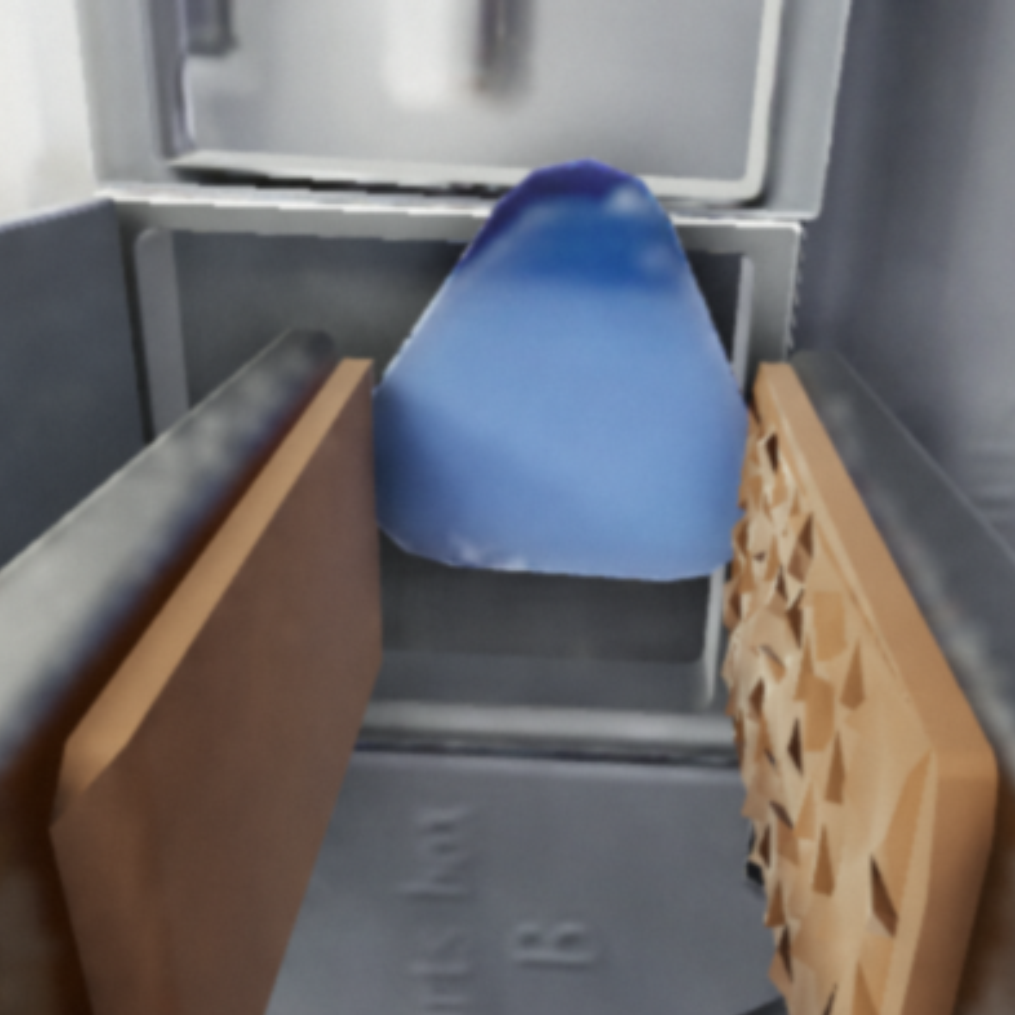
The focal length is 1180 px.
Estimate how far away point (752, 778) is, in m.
0.072
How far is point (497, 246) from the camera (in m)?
0.077
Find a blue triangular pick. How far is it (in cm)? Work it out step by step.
Position in the image: (564, 409)
Edges: (555, 573), (568, 160)
Size in pixels = sqrt((568 - 555)^2 + (573 - 160)^2) = 413 px
True size ≈ 2.9 cm
Depth = focal length * true size / size in pixels = 1180 * 2.9 / 413 = 8.3 cm
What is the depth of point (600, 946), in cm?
10.5
